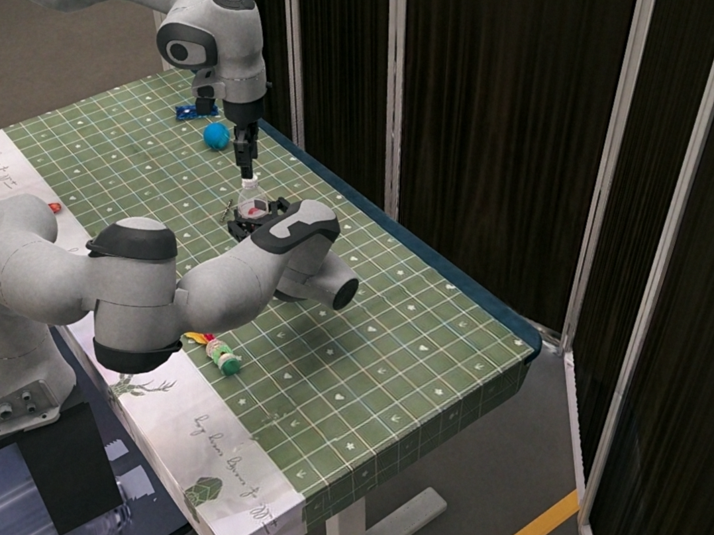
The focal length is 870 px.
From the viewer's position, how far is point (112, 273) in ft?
3.735

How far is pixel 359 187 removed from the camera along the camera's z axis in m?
2.726

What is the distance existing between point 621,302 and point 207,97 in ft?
3.289

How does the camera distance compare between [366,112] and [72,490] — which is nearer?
[72,490]

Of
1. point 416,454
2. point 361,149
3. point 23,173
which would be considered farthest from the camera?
point 361,149

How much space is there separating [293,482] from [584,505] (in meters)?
0.985

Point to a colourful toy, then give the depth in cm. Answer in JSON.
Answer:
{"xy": [213, 348], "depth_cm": 162.1}

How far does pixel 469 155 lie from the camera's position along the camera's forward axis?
234.5 cm

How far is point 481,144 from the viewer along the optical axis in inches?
90.62

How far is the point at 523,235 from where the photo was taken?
7.952 feet

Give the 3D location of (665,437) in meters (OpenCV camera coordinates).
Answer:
(0.567, 0.313, 1.603)

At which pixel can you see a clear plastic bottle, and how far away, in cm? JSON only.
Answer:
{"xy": [255, 196], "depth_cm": 169.4}

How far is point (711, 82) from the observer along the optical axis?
4.428ft

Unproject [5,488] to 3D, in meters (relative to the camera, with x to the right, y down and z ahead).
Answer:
(-0.747, 0.470, 1.817)

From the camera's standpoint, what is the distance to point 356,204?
1.986m

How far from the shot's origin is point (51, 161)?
2.127m

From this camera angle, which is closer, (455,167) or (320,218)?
(320,218)

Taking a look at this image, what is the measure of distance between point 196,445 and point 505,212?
1234 mm

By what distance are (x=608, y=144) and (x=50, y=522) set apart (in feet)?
5.002
